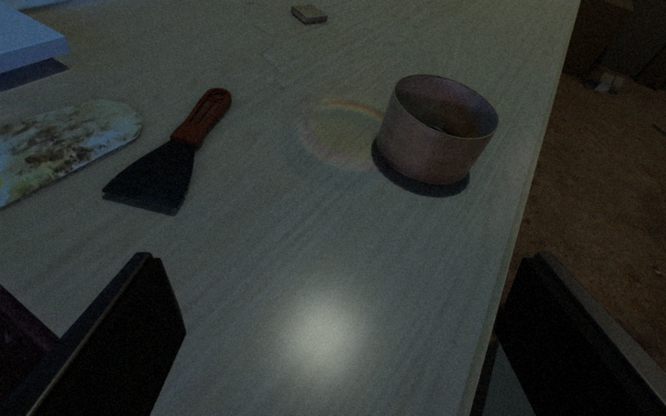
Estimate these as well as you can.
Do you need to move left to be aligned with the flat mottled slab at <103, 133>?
Yep
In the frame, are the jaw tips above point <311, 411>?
Yep
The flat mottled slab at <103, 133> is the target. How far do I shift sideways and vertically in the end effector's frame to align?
21.7 cm left and 3.5 cm down
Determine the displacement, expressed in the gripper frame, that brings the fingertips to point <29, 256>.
21.0 cm left, 8.0 cm down and 11.4 cm forward
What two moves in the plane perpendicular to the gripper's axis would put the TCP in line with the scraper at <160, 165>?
15.4 cm left and 5.4 cm down
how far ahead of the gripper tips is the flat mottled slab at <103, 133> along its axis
23.8 cm
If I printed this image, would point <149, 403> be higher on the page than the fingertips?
Nope
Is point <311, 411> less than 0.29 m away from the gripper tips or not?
Yep
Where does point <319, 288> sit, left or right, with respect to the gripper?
Left
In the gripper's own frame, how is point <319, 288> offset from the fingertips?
1.3 cm left, 11.6 cm down and 11.9 cm forward
